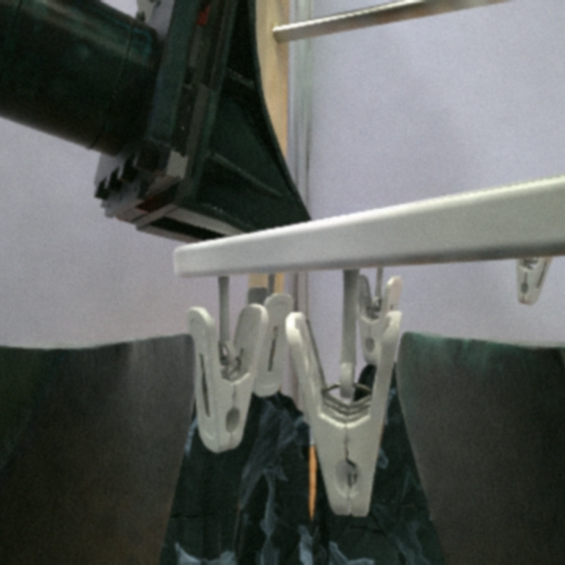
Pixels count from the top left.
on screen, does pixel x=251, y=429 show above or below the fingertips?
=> below
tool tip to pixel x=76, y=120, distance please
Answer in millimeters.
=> 140 mm
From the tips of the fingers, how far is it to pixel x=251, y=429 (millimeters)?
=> 182 mm
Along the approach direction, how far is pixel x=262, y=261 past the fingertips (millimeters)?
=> 40 mm
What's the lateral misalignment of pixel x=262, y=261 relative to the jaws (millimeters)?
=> 9 mm to the left
